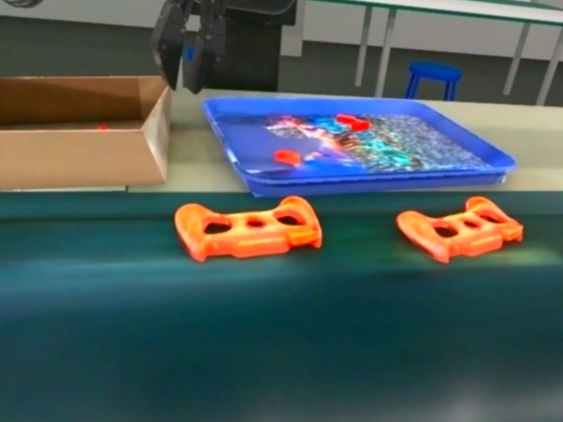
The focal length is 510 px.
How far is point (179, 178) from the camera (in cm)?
62.2
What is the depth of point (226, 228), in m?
0.529
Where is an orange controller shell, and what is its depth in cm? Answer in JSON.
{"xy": [483, 243], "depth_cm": 54.3}
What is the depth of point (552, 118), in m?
1.082
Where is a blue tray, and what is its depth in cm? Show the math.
Position in the image: (342, 162)
Edges: (223, 147), (496, 147)
Size in the image = 496 − 223 = 273 px
Real size ≈ 41.0 cm
Distance = focal length × real size / size in the image = 510 × 41.0 / 273 = 76.6 cm
